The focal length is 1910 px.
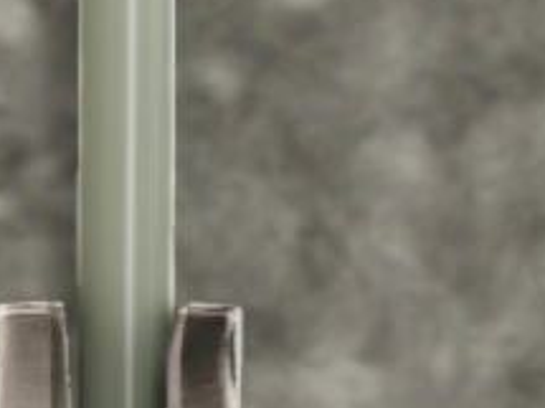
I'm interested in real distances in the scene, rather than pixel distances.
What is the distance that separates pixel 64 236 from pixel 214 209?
0.020 m

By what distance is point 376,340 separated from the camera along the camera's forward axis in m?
0.256

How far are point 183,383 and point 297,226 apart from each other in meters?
0.072

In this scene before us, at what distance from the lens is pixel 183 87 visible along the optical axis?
24.9 centimetres

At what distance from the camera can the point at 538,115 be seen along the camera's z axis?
0.846 ft

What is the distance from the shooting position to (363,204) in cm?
25.4

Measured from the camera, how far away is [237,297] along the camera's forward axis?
9.91 inches

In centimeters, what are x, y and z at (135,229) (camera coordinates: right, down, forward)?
(-1.4, 0.3, 19.5)

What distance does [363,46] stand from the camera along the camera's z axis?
25.3cm

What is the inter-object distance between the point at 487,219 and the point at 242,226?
33mm

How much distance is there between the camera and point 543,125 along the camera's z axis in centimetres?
25.8

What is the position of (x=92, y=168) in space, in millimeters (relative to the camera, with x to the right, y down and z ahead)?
(-18, -4, 195)

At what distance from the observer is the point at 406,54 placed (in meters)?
0.254

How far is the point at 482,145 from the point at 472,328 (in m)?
0.024

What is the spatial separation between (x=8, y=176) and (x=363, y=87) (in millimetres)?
48

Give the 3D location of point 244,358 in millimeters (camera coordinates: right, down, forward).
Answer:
(-4, 20, 253)

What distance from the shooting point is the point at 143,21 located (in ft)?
0.635

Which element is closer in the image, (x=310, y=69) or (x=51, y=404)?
(x=51, y=404)

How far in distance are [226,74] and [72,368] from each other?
0.044 metres
